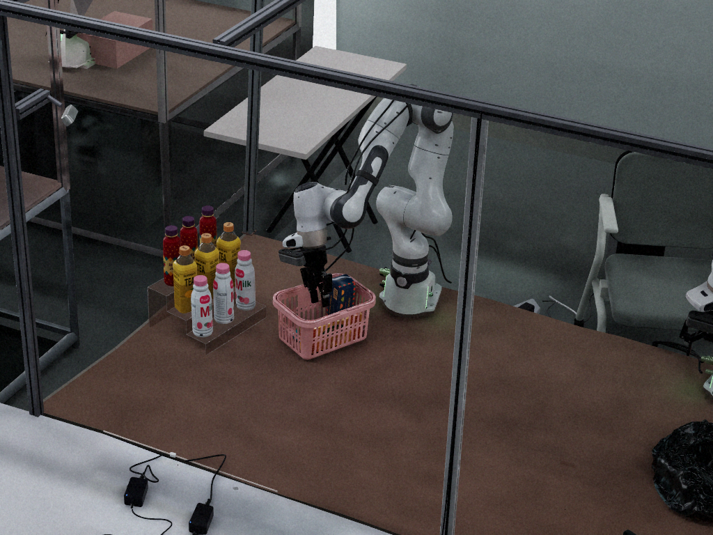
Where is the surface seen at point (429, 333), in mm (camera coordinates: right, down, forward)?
(226, 205, 4363)

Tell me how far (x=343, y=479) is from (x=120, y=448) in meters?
0.62

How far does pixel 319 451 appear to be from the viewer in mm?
3830

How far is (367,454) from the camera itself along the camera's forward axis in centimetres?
382.5

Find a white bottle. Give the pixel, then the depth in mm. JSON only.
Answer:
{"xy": [223, 295], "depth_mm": 4222}

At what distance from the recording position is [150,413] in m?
3.95

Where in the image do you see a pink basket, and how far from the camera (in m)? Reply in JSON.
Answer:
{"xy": [305, 295], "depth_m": 4.301}

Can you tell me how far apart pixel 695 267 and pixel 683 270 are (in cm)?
5.9

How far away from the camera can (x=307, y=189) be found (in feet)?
13.30

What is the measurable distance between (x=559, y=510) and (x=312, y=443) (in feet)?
2.28

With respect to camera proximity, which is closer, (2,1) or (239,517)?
(2,1)

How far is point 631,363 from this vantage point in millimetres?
4261

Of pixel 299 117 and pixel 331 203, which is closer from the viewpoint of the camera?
pixel 331 203

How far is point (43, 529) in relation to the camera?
11.523 feet

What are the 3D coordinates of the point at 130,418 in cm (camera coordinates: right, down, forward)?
(-63.1, 42.1, 392.3)

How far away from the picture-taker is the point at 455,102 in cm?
291.4

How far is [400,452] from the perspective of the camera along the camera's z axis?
383.9 cm

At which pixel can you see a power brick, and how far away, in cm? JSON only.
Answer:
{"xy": [200, 510], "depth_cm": 355.4}

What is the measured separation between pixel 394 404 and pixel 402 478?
1.105ft

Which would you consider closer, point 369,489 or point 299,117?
point 369,489
